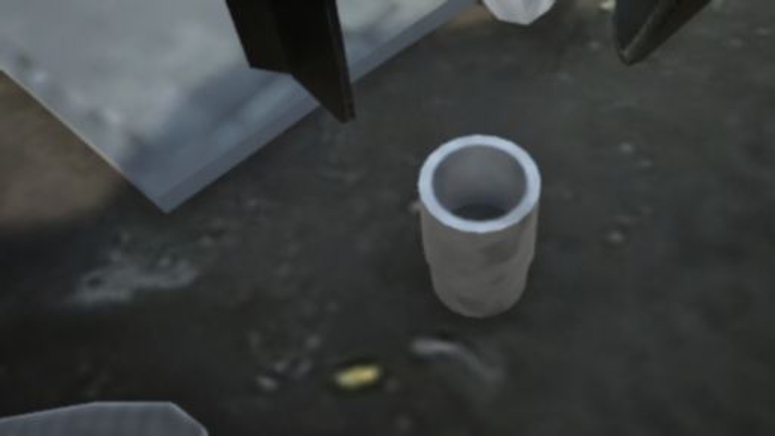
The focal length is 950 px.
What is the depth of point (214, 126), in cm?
26.9
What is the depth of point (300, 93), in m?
0.274
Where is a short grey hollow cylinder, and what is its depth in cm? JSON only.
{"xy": [494, 239], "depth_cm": 20.5}
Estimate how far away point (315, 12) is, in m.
0.113
